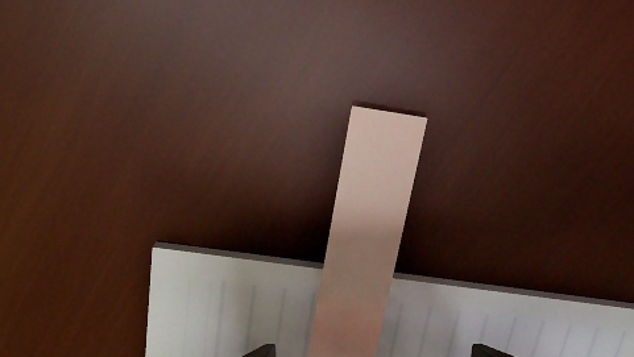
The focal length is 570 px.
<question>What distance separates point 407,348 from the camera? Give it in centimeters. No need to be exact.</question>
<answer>Approximately 16 cm</answer>
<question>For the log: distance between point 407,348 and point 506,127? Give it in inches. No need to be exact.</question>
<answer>Approximately 3 in</answer>
